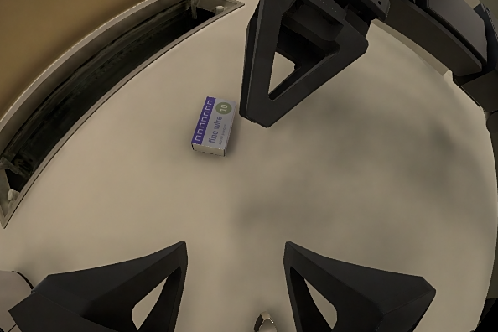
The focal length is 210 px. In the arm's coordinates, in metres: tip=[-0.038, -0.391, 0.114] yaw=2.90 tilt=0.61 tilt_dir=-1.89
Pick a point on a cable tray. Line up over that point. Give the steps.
Cable tray: pixel (7, 121)
Where the gripper would land: (232, 250)
Error right in the picture ≈ -0.250 m
Error up in the picture ≈ 0.085 m
Picture right, in the arm's axes = (cos(yaw), sin(yaw)) = (cos(2.90), sin(2.90)) = (-0.971, 0.239)
Picture up, in the arm's axes = (-sin(yaw), cos(yaw)) = (-0.239, -0.971)
Move = error right × picture right + error up × picture up = -0.250 × (-0.971, 0.239) + 0.085 × (-0.239, -0.971) = (0.222, -0.142) m
Goal = tip + move = (-0.038, -0.391) + (0.222, -0.142) = (0.184, -0.533) m
Distance to move = √(0.222² + (-0.142)²) = 0.264 m
Lined up before moving (within 0.02 m)? 0.264 ≥ 0.02, so no
